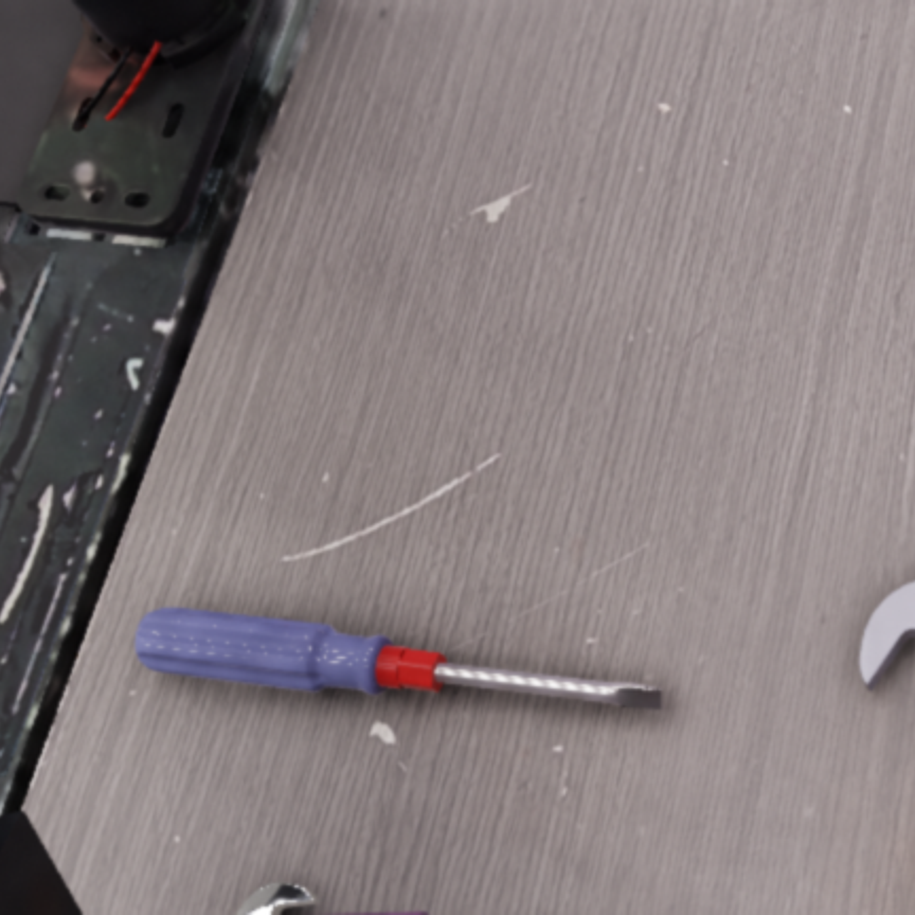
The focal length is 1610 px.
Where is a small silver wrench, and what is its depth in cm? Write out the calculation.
Position in the image: (261, 899)
Endpoints: (241, 907), (309, 889)
Span in the image = sqrt((309 - 241)^2 + (907 - 889)^2) = 70 px
Physical span: about 2.2 cm
Distance = focal length * physical span / span in the image = 1610 * 2.2 / 70 = 50.6 cm
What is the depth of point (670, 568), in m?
0.506
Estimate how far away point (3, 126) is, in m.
0.637
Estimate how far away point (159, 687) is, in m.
0.530
